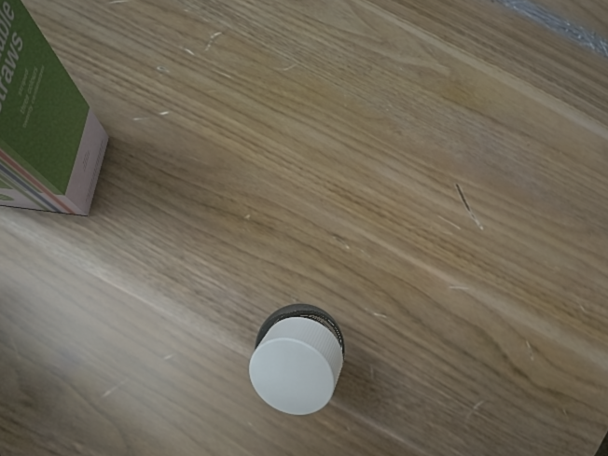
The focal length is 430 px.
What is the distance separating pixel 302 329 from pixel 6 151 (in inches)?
5.92

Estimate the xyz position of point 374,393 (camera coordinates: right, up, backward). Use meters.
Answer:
(0.044, -0.104, -0.261)

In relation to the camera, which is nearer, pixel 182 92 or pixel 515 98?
pixel 182 92

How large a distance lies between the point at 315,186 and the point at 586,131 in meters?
0.230

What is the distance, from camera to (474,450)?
0.846 feet

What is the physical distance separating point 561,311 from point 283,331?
223 mm

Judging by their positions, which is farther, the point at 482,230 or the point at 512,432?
the point at 482,230

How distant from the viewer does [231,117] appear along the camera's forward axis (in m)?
0.306

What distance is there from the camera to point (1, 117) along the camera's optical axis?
178mm

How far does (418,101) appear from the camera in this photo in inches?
12.94

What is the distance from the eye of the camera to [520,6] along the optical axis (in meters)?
0.370

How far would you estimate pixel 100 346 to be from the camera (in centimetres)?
25.2

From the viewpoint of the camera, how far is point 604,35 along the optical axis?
372 mm

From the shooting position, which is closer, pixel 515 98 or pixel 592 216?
pixel 592 216

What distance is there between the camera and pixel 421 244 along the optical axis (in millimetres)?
294

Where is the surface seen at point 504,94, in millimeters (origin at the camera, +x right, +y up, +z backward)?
(161, 107, -340)

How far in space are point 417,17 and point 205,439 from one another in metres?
0.348
